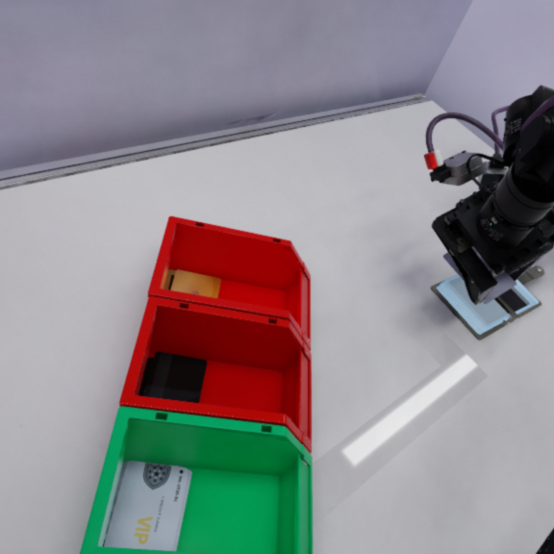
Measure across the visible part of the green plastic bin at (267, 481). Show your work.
Physical size: about 18.5 cm
Opposite edges: (99, 479), (312, 479)
Size in the image = 312 - 99 = 213 px
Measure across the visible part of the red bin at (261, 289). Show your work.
Physical size: about 18.3 cm
Opposite edges: (159, 248), (310, 299)
Size in the image = sqrt((310 - 159)^2 + (299 - 248)^2) = 159 px
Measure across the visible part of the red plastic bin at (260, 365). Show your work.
Physical size: about 18.2 cm
Opposite edges: (134, 346), (311, 390)
Size in the image = sqrt((311 - 134)^2 + (390 - 346)^2) = 182 px
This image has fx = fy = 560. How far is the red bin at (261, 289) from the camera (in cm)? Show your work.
Distance from the camera = focal length * physical size / size in the image = 560 * 18.3 / 159 = 64.5 cm
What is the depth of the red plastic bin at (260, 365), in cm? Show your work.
Distance from the camera = focal length * physical size / size in the image = 560 * 18.2 / 182 = 56.0 cm
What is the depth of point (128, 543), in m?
0.461
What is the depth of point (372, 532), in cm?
54.5
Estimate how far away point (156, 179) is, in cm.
78.0
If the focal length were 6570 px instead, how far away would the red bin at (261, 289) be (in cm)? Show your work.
Distance from the camera = focal length * physical size / size in the image = 6570 * 18.3 / 159 = 756.2 cm
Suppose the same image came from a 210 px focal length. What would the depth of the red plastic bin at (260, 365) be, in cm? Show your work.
Distance from the camera = focal length * physical size / size in the image = 210 * 18.2 / 182 = 21.0 cm
